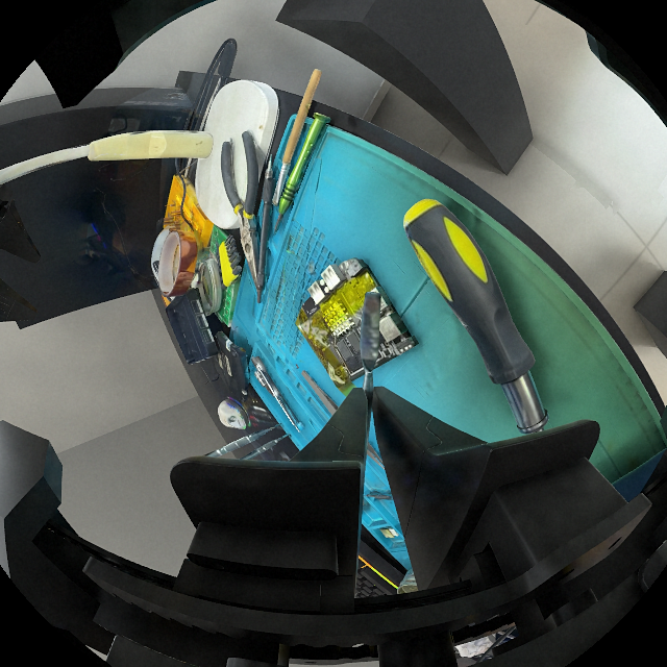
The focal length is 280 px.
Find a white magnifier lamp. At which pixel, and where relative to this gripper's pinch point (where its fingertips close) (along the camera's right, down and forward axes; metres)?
(250, 103), offset (-0.092, -0.245, 0.088)

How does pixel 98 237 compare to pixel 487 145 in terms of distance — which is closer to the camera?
pixel 98 237

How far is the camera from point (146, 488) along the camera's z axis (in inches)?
41.58

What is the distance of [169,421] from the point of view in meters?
1.350

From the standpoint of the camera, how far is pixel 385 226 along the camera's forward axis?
6.63 inches

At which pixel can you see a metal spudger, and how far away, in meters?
[371,317], 0.085 meters

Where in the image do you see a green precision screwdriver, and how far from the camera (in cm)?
(294,184), 19.6 cm

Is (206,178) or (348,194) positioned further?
(206,178)

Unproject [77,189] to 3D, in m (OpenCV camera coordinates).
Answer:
(-0.402, -0.227, 0.265)

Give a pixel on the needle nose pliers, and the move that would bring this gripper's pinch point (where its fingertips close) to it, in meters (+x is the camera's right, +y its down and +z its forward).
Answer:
(249,145), offset (-0.088, -0.196, 0.098)

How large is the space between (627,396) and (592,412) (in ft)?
0.078

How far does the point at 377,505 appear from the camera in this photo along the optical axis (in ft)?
0.796

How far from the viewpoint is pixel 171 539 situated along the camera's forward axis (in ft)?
3.116

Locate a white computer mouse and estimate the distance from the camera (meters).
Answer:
(236, 417), 0.404 meters

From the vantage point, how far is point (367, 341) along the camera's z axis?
90 millimetres

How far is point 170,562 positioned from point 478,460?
1.592m

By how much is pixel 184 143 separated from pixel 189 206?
106mm

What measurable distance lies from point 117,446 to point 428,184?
170.3 centimetres

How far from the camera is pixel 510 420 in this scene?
5.61 inches

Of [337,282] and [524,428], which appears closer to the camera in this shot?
[524,428]

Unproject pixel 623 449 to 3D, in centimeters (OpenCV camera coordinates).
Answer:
(16.9, 6.7, 8.8)

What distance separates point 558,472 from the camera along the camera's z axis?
0.033m
